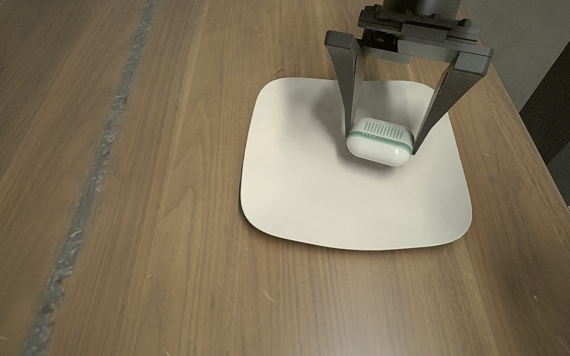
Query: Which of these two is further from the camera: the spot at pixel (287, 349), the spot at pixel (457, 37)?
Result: The spot at pixel (287, 349)
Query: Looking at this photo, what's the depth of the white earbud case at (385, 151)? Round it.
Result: 33 centimeters
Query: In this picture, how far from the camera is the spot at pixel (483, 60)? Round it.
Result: 23 centimeters
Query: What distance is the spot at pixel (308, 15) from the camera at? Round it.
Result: 54 centimeters
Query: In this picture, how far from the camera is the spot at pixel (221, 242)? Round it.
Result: 33 centimeters
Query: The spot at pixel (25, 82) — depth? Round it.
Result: 47 centimeters
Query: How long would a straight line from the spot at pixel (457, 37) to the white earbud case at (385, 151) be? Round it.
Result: 11 centimeters
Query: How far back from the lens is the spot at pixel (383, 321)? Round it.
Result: 29 centimeters
